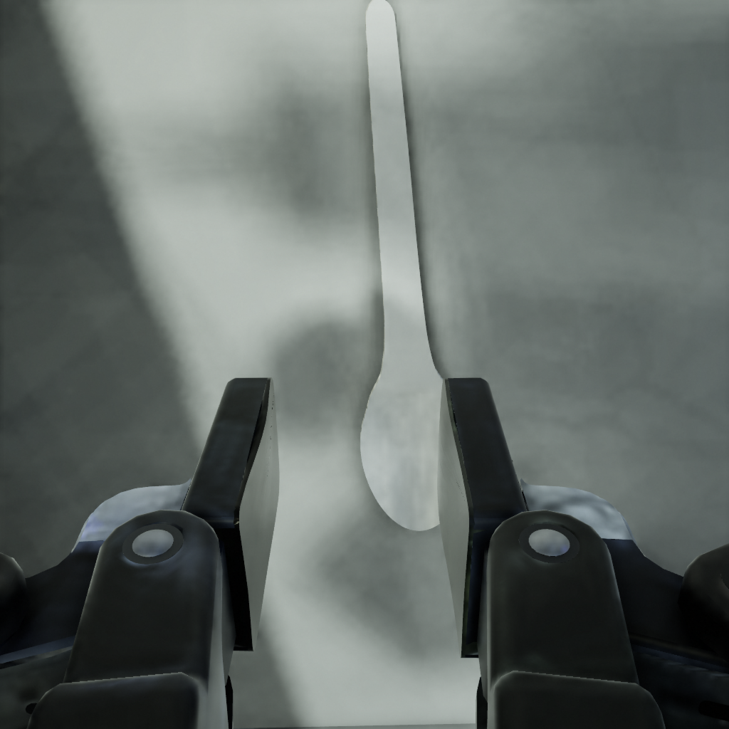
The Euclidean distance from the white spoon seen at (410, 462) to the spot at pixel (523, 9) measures 0.131 m.
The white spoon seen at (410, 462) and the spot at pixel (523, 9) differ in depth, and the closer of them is the spot at pixel (523, 9).
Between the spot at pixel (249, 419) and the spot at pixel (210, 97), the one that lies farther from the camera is the spot at pixel (210, 97).
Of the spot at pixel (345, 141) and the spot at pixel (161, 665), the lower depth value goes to the spot at pixel (161, 665).
